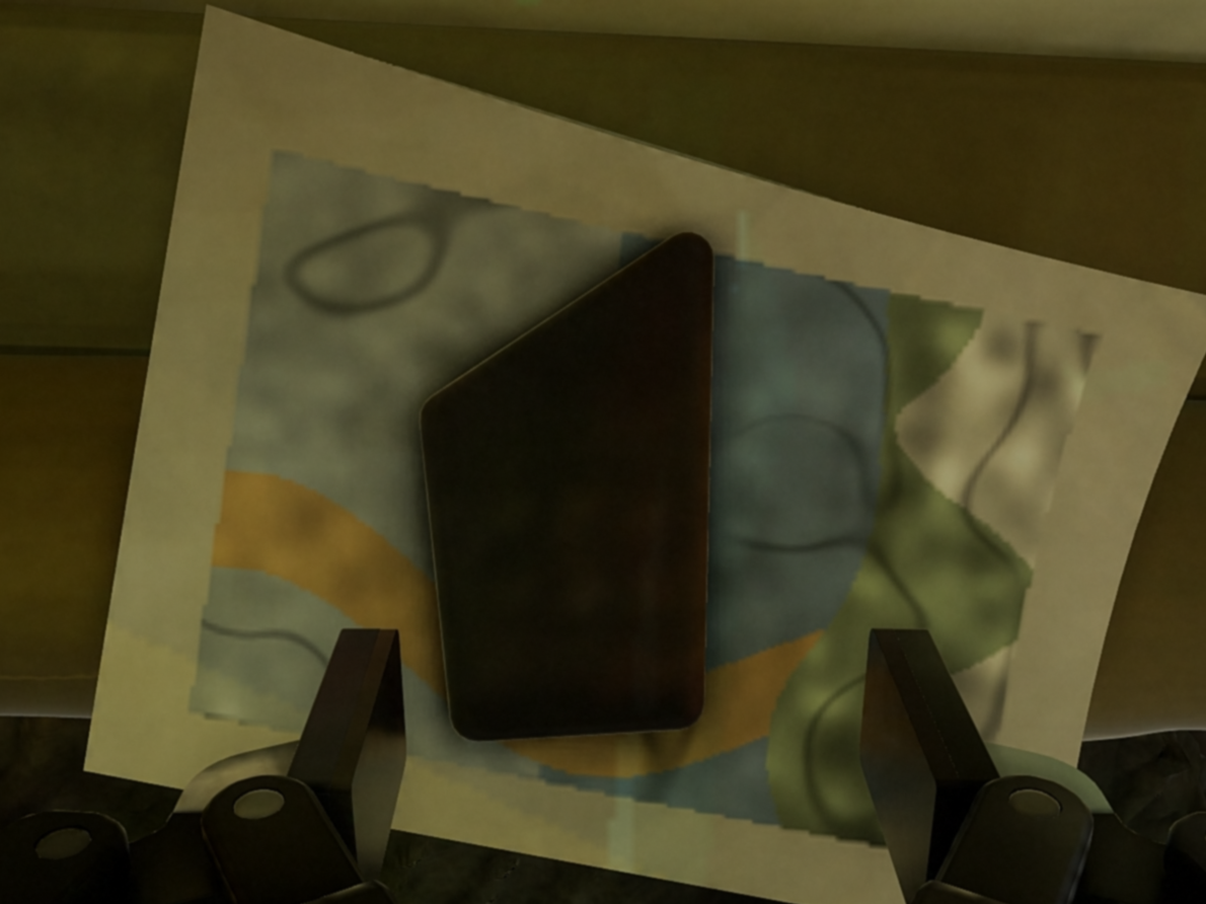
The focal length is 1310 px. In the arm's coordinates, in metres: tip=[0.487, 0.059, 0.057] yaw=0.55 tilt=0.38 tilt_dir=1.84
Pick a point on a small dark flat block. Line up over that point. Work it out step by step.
Small dark flat block: at (579, 558)
Where the gripper would land: (597, 626)
Offset right in the picture ≈ -0.003 m
Offset up in the picture ≈ 0.012 m
Picture right, in the arm's axes = (cos(yaw), sin(yaw)) = (cos(0.55), sin(0.55)) = (0.853, 0.523)
Picture up, in the arm's axes = (-sin(yaw), cos(yaw)) = (-0.523, 0.853)
Move = offset right × picture right + offset up × picture up = -0.003 × (0.853, 0.523) + 0.012 × (-0.523, 0.853) = (-0.009, 0.009) m
Goal = tip + move = (0.487, 0.059) + (-0.009, 0.009) = (0.478, 0.068) m
Length of the move = √((-0.009)² + 0.009²) = 0.013 m
Lined up already (within 0.02 m)? 0.013 < 0.02, so yes
